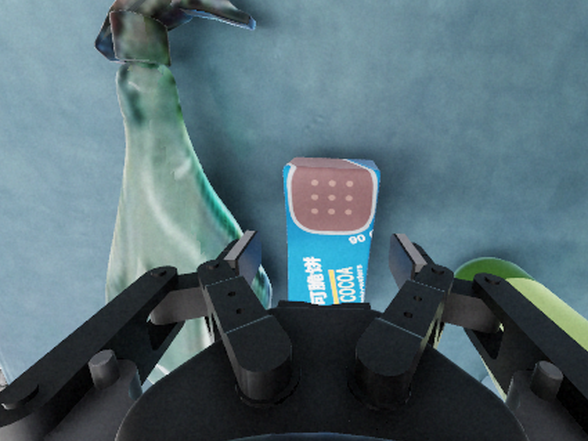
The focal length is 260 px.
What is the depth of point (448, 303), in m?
0.100
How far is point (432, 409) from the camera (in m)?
0.053
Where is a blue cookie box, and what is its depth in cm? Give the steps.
Location: (325, 220)
Edge pixels: (288, 231), (371, 231)
Size in the image = 371 - 288 = 83 px
True size ≈ 5.2 cm
Distance from the camera = focal length · true size / size in the image = 260 · 5.2 / 83 = 16.3 cm
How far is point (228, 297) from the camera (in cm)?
7.8
